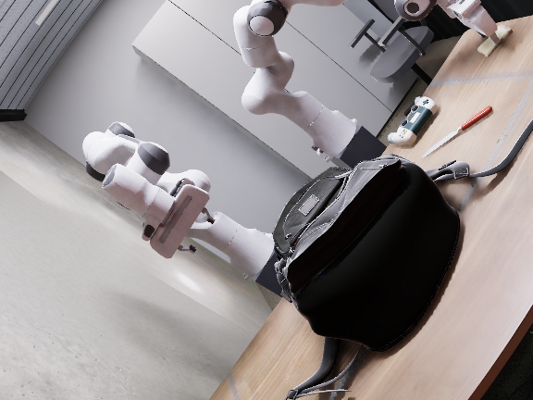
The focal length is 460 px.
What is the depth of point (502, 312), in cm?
63.4
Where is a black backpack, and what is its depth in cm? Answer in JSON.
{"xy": [402, 244], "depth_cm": 78.3}
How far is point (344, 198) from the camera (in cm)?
91.3
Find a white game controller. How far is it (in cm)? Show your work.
Location: (427, 106)
Edge pixels: (396, 144), (430, 99)
Size in the image = √((430 − 396)² + (144 − 99)²) = 56 px
Physical size ≈ 15.2 cm
Distance = focal length × physical size ÷ size in the image = 460 × 15.2 ÷ 56 = 124.9 cm
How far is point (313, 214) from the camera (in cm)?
108.8
